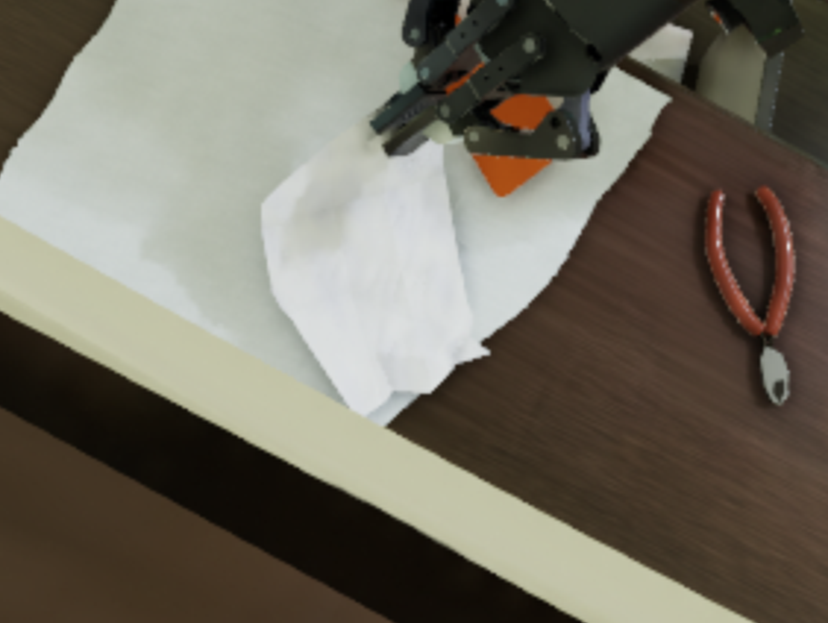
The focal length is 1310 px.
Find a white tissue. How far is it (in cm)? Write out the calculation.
Position in the image: (350, 236)
Edge pixels: (296, 323), (451, 216)
Apparent size = √((451 - 296)² + (323 - 216)²) = 188 px
Real size ≈ 10.1 cm
Depth = focal length · real size / apparent size = 1310 · 10.1 / 188 = 70.4 cm
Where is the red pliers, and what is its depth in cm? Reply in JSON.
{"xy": [773, 359], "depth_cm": 73.5}
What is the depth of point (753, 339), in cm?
74.4
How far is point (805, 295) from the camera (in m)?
0.754
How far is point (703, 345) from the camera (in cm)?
74.0
